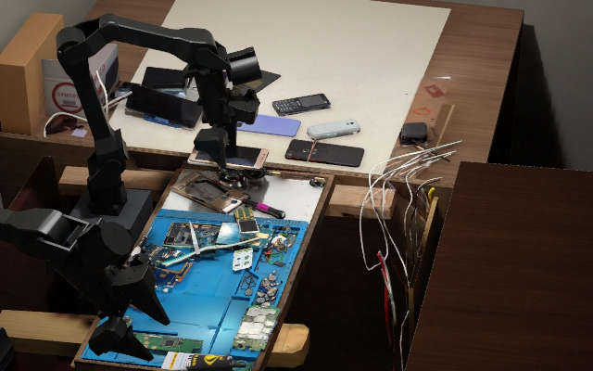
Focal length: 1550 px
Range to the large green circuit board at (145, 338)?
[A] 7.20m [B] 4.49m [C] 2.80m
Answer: C
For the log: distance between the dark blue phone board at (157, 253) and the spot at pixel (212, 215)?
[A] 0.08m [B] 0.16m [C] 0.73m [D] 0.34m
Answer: B
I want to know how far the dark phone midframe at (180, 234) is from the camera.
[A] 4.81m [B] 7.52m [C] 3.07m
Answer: C
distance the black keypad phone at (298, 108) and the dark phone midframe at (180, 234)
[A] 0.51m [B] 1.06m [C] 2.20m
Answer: A
